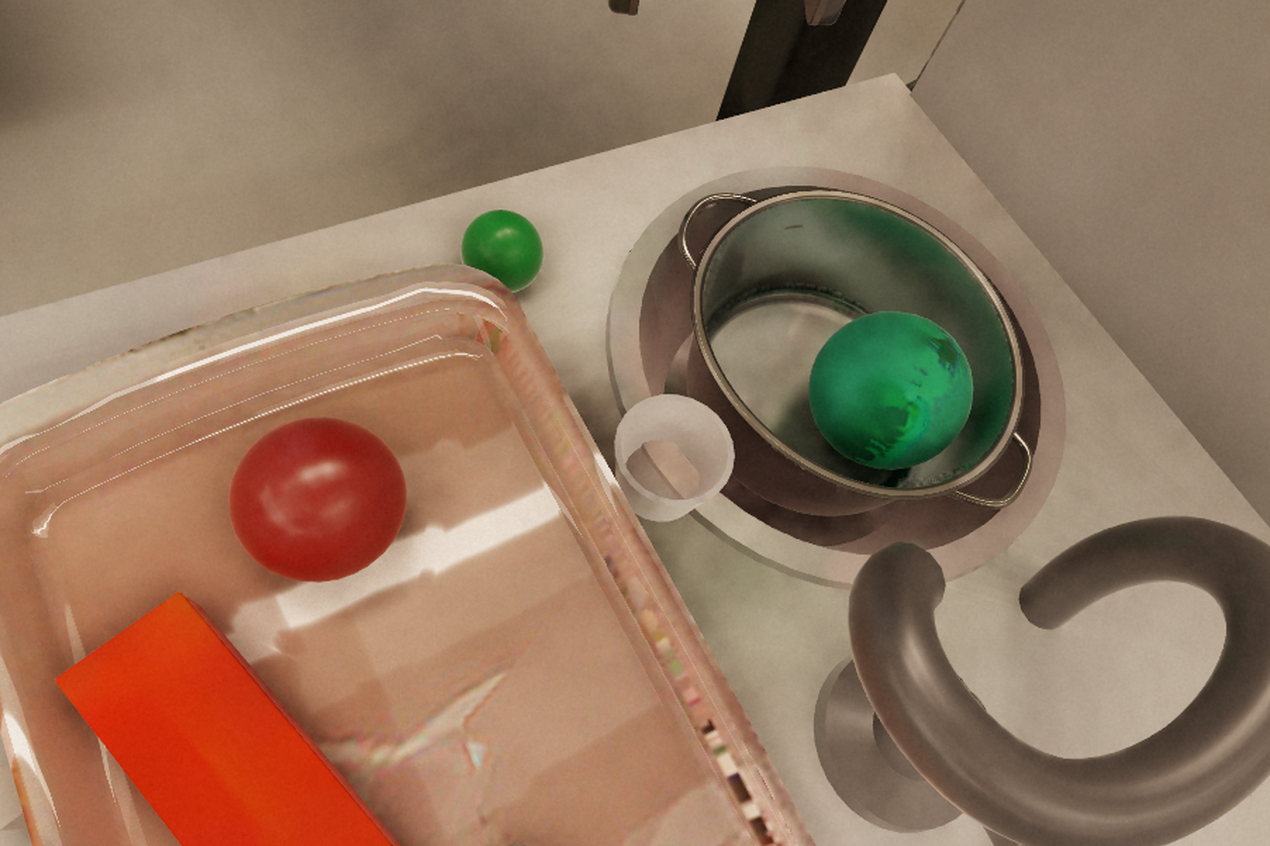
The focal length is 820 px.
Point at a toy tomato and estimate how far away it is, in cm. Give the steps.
Position in the image: (313, 486)
Edge pixels: (317, 416), (317, 582)
Apparent span = 582 − 416 = 166 px
Actual span ≈ 3.9 cm
Distance = focal length × actual span / apparent span = 820 × 3.9 / 166 = 19.3 cm
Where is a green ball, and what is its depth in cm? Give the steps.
Position in the image: (893, 383)
Edge pixels: (833, 333), (947, 447)
Apparent span = √((947 − 833)² + (447 − 333)²) = 161 px
Actual span ≈ 5.6 cm
Distance = focal length × actual span / apparent span = 820 × 5.6 / 161 = 28.5 cm
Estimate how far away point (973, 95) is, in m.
0.337
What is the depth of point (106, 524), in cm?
20.5
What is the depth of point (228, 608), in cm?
20.2
